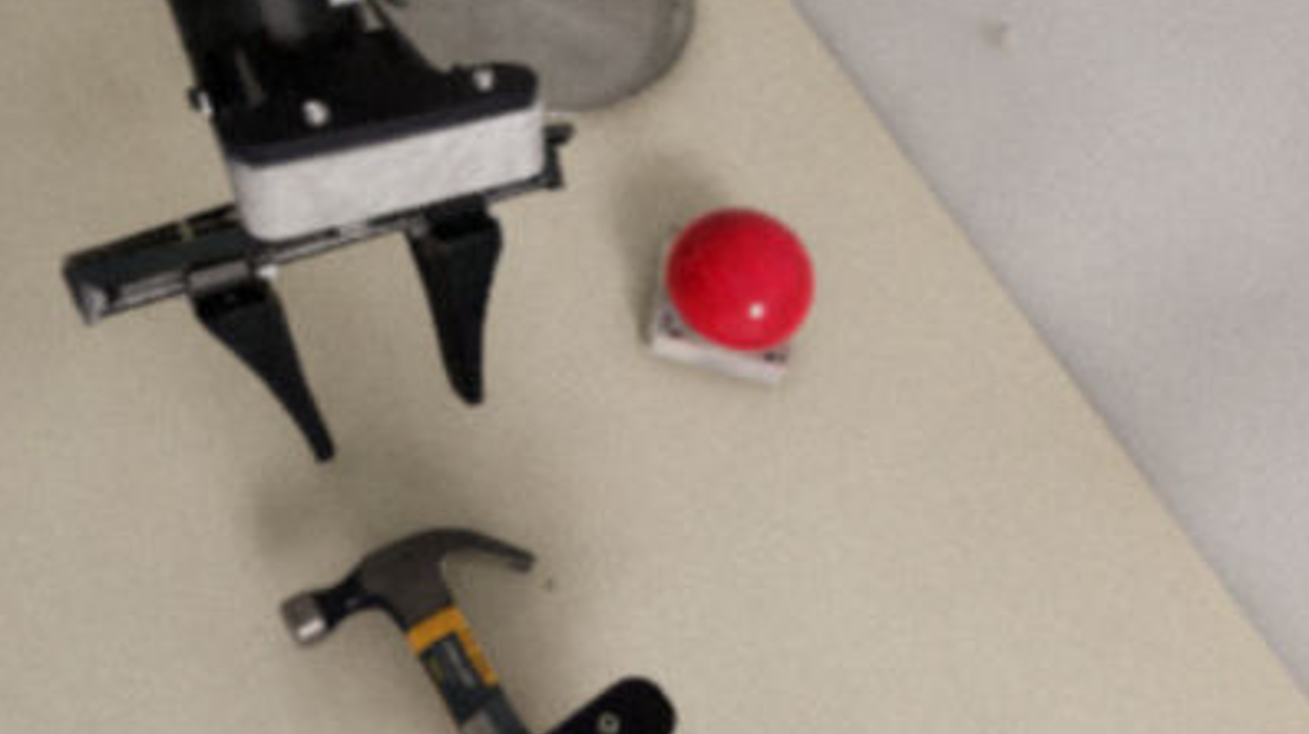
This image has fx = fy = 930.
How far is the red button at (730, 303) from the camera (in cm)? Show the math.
Actual span ≈ 9.8 cm
Edge pixels: (714, 370), (754, 208)
Span in pixels = √((754 − 714)² + (370 − 208)²) = 167 px
Depth = focal length × actual span / span in pixels = 930 × 9.8 / 167 = 54.6 cm
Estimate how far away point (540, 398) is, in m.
0.53
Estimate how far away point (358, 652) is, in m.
0.45
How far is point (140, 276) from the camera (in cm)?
28.7
